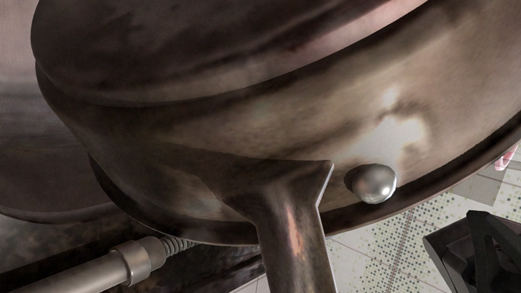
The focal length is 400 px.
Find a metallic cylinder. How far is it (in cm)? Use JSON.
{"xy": [135, 260], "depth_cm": 25.0}
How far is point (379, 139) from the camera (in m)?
0.092
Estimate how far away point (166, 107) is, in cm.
9.3
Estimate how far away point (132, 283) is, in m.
0.253
